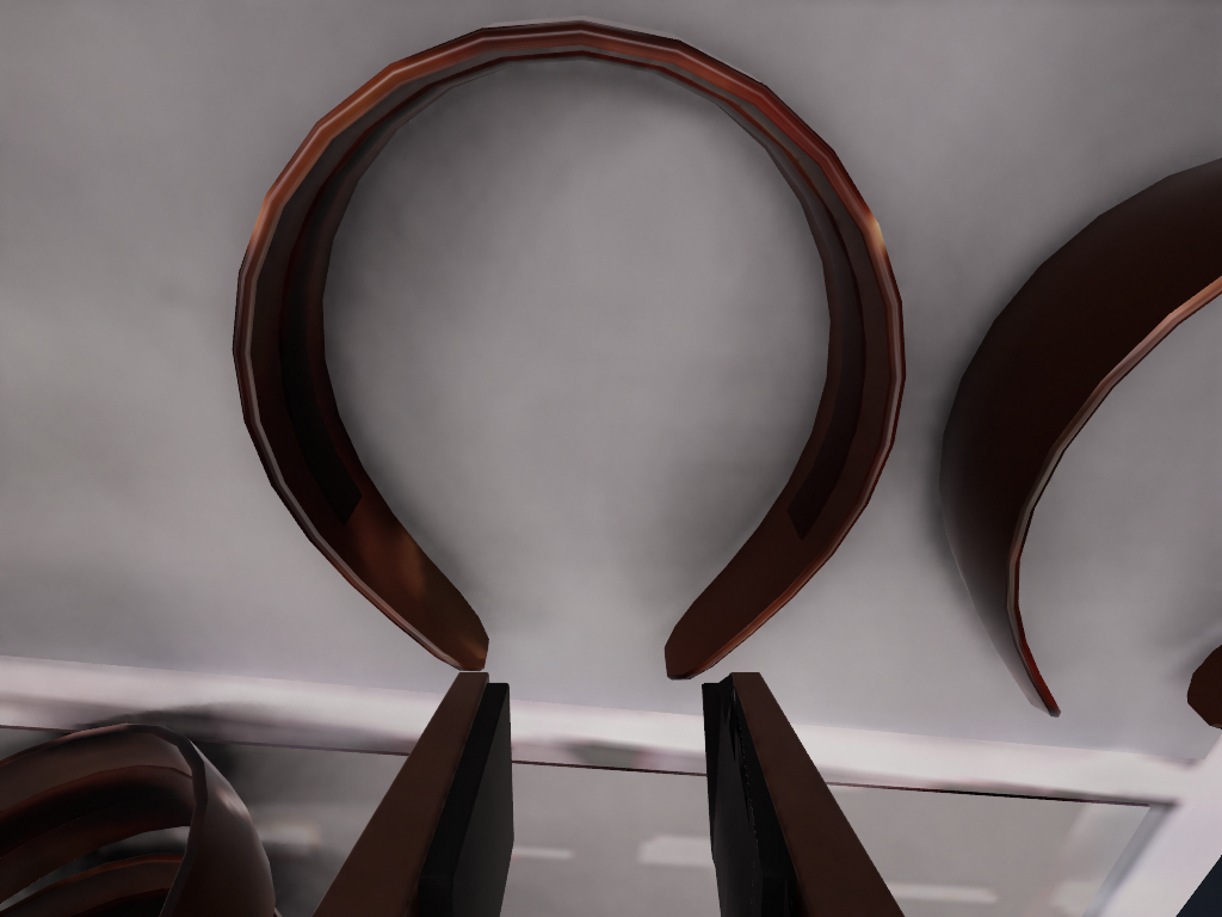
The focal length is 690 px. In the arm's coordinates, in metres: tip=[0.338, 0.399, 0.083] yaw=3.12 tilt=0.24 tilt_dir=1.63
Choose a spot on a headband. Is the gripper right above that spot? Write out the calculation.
Headband: at (285, 356)
Spot straight below the gripper: (603, 473)
Gap right in the picture: about -0.066 m
Gap up in the picture: about 0.041 m
Picture right, in the arm's axes = (cos(yaw), sin(yaw)) = (cos(3.12), sin(3.12)) = (-1.000, 0.022)
Picture up, in the arm's axes = (-sin(yaw), cos(yaw)) = (-0.022, -1.000)
Move = gap right * picture right + gap up * picture up = -0.066 * (-1.000, 0.022) + 0.041 * (-0.022, -1.000) = (0.065, -0.042) m
Target = tip + move = (0.338, 0.399) + (0.065, -0.042) = (0.403, 0.357) m
Distance to move = sqrt(0.065^2 + (-0.042)^2) = 0.077 m
Lined up (within 0.02 m)? 0.077 >= 0.02, so no
